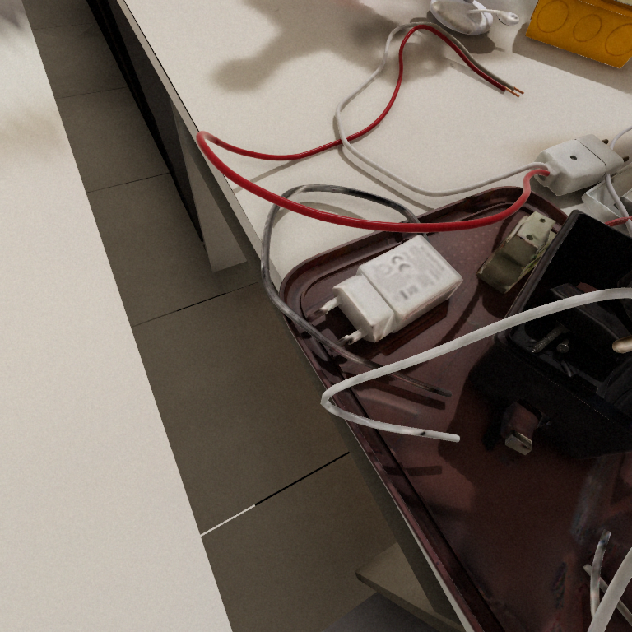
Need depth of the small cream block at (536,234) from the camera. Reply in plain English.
The camera is separated from the small cream block at (536,234) by 7.1 inches.
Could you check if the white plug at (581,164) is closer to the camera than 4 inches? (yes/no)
No
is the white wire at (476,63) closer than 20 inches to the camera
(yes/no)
Yes
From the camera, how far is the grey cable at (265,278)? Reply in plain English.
The estimated depth of the grey cable at (265,278) from the camera is 6.9 inches.
